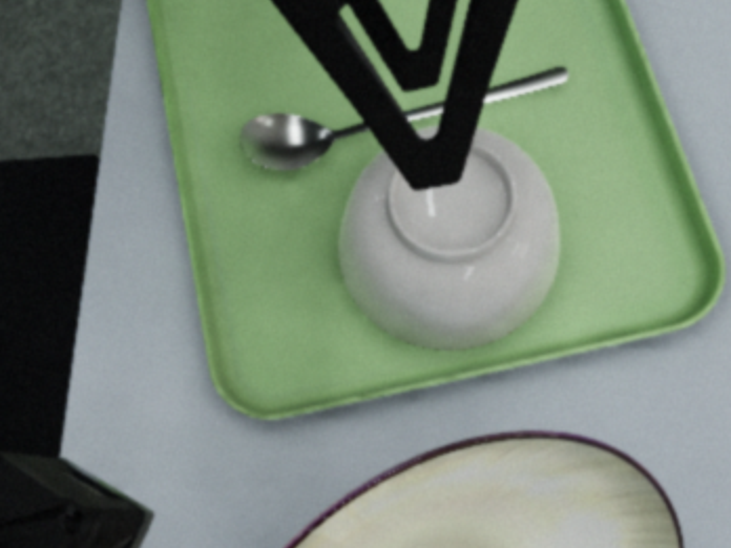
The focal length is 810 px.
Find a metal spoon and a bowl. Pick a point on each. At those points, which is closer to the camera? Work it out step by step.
Metal spoon: pixel (288, 135), depth ≈ 46.8 cm
Bowl: pixel (507, 259), depth ≈ 37.3 cm
Depths: 37.3 < 46.8
Closer to the camera: bowl
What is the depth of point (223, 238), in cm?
46.2
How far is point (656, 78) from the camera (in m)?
0.444
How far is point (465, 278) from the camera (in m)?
0.374
